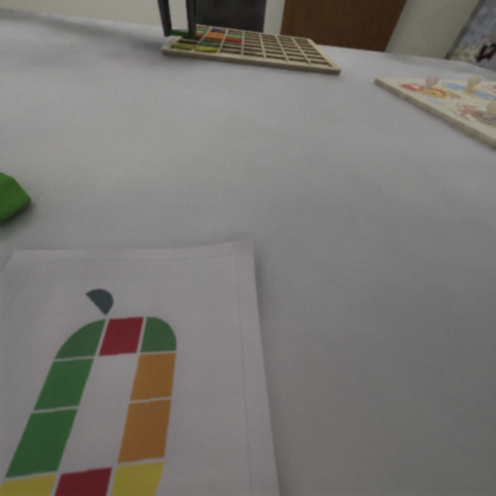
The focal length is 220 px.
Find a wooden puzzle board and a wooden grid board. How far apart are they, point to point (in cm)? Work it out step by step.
Wooden puzzle board: pixel (439, 108), depth ~ 21.1 cm
Wooden grid board: pixel (292, 47), depth ~ 34.9 cm
Difference in the image plane ~ 21.8 cm
Depth difference = 34.9 - 21.1 = 13.8 cm
Straight-line distance = sqrt(difference in the image plane**2 + depth difference**2) = sqrt(21.8**2 + 13.8**2) = 25.8 cm
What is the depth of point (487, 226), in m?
0.112
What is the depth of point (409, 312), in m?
0.077
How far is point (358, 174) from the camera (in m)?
0.132
